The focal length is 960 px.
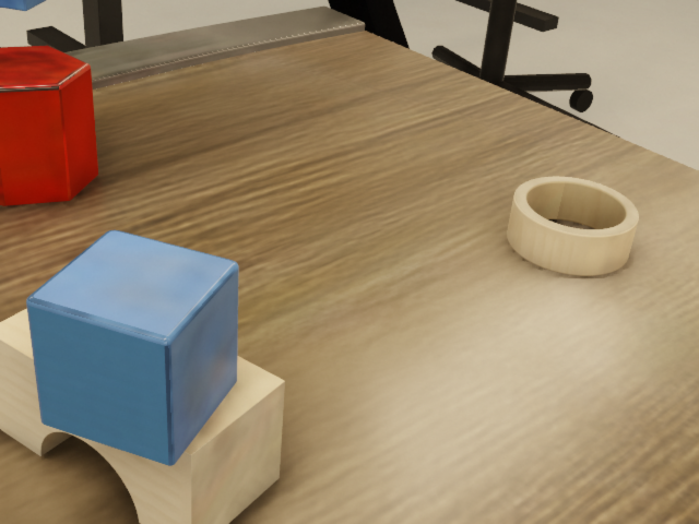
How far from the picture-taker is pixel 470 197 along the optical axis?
34.8cm

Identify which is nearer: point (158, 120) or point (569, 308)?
point (569, 308)

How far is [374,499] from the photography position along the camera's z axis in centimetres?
21.8

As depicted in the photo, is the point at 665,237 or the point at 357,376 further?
the point at 665,237

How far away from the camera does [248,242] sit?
1.014 ft

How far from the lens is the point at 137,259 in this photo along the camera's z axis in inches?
7.33

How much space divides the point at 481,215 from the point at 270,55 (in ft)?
0.549

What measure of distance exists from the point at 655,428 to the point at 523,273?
0.075 m

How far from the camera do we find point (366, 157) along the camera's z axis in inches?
14.53

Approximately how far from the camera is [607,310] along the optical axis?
11.48 inches

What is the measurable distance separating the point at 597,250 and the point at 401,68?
185mm

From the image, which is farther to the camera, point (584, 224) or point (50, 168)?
point (584, 224)

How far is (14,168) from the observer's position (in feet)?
1.017

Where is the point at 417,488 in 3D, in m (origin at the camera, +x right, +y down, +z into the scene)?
(0.016, 0.052, 0.222)

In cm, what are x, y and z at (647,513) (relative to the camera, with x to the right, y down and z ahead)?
(6.8, 5.8, 22.1)

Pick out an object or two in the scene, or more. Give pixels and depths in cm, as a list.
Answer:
- wooden ring [526,239]: 30.9 cm
- blue cube [99,354]: 17.2 cm

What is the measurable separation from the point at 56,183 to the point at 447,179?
0.140m

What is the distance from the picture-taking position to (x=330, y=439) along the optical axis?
0.234 m
